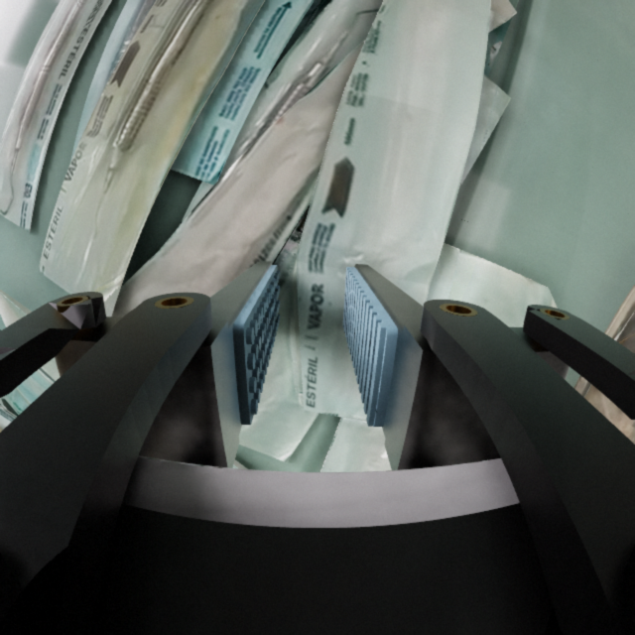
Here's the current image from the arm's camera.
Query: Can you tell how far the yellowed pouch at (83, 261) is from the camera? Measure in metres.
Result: 0.103 metres
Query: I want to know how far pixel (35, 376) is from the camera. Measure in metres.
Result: 0.117 metres
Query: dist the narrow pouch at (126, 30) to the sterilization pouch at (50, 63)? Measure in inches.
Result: 1.7 inches
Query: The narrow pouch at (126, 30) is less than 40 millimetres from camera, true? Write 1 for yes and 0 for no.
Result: 0
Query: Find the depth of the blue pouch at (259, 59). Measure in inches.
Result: 3.3 inches
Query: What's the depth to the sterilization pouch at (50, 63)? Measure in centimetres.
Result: 7.7 centimetres
